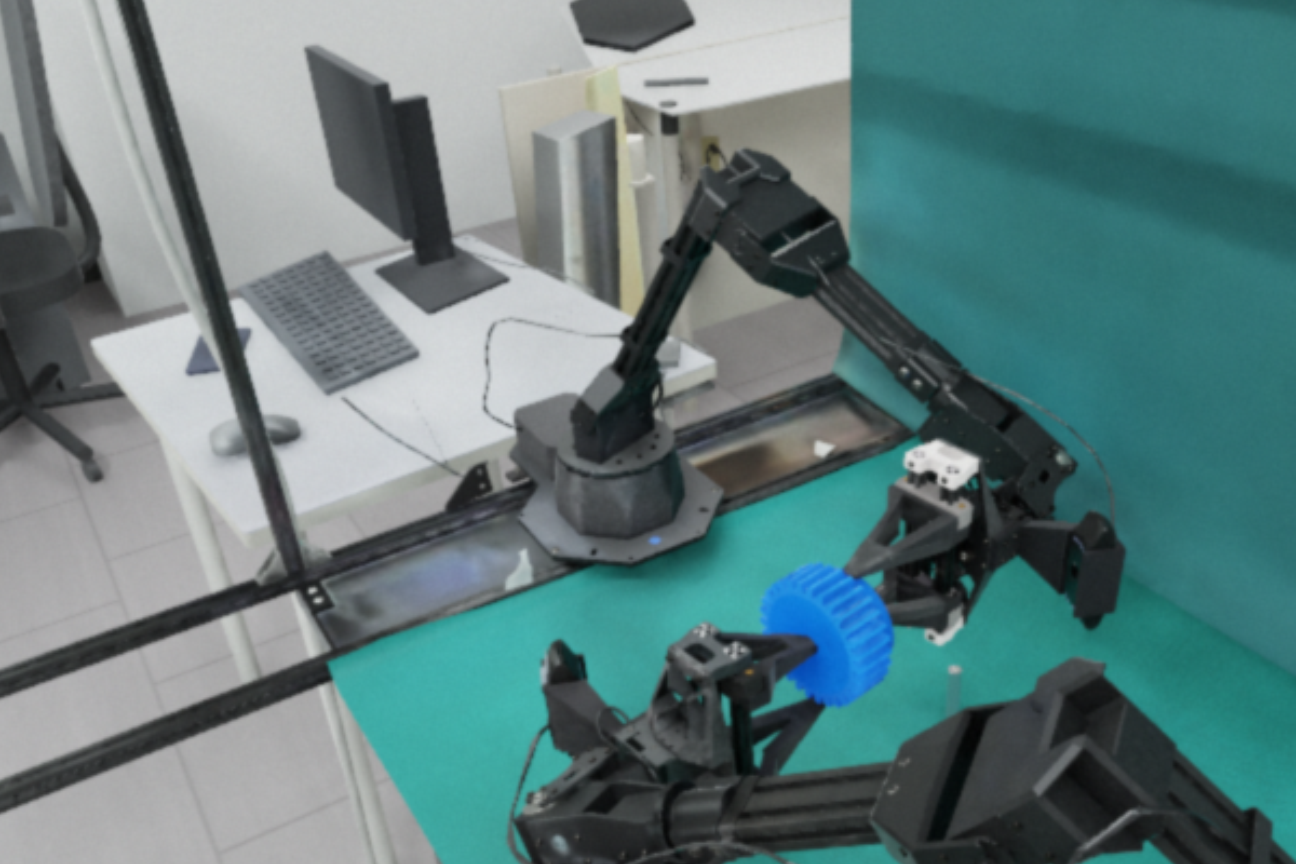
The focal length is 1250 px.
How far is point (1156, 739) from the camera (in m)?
0.56
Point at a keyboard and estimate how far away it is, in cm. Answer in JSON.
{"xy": [320, 297], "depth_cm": 199.3}
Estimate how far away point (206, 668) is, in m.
2.38
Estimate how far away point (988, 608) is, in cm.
120.8
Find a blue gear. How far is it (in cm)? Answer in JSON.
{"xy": [860, 651], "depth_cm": 82.9}
